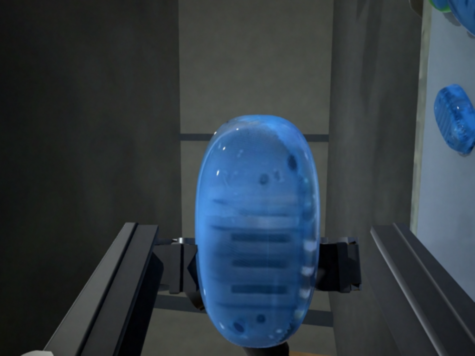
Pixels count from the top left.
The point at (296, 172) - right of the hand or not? Yes.
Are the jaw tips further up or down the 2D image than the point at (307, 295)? The jaw tips are further up in the 2D image.
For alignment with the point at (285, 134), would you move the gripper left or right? Right, as far as I can tell.
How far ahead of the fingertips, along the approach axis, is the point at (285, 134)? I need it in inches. 0.8 in ahead.
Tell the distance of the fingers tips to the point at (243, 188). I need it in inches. Close to 0.7 in.
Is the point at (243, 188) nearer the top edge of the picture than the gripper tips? Yes.
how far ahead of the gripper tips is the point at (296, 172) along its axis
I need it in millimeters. 10 mm more.
